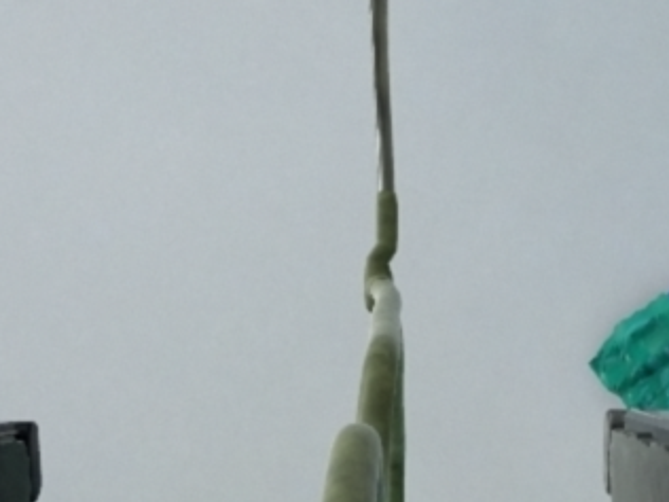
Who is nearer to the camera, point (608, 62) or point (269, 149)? point (608, 62)
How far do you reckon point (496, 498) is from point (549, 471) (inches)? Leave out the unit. 2.0
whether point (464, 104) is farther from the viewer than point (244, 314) nope
